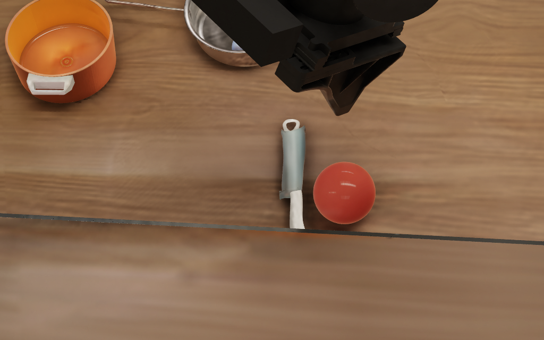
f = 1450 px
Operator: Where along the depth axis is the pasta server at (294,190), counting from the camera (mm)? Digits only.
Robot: 1087
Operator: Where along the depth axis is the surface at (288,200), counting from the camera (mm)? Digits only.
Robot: 1094
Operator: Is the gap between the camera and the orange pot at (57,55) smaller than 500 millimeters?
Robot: No.
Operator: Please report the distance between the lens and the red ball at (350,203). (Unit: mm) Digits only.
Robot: 1046
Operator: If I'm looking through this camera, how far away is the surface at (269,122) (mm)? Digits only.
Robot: 1135
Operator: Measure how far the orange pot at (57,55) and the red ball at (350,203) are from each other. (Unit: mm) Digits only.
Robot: 291
